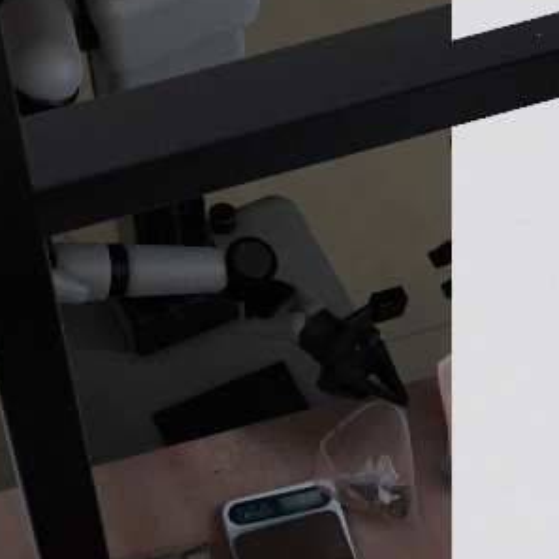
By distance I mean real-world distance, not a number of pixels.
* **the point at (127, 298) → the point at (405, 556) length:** 0.8 m.
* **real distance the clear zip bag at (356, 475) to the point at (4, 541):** 0.4 m.
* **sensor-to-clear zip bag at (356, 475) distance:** 3.2 m.
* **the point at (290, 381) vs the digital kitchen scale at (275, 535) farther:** The point at (290, 381).
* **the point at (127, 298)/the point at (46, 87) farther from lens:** The point at (127, 298).
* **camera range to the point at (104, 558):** 2.0 m.
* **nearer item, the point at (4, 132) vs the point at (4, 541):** The point at (4, 132).
